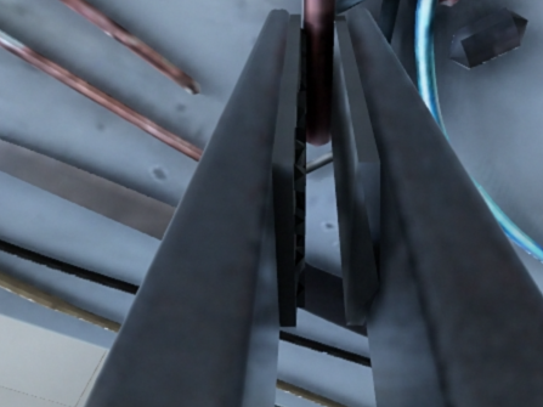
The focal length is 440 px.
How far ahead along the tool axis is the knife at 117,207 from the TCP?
3.4 cm

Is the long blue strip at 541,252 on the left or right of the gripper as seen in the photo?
right

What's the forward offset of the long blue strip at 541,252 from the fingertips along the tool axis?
3.3 cm

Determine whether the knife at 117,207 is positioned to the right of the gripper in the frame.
no

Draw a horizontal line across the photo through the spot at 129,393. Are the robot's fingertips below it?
no

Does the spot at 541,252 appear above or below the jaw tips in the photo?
below

